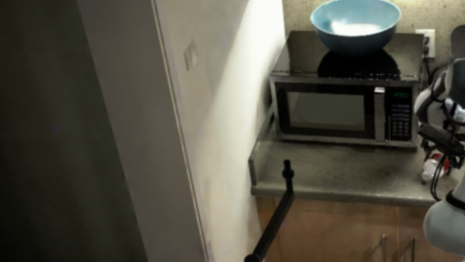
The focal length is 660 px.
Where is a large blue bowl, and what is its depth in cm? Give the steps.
Location: (380, 22)
Edges: (313, 27), (397, 27)
Span in the image = 397 - 313 = 84 px
Physical span ≈ 26.5 cm
Depth = focal length × physical span / span in the image = 660 × 26.5 / 84 = 208.2 cm
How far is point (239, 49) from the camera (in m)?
1.934
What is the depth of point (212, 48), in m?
1.706
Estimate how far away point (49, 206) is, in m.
2.857
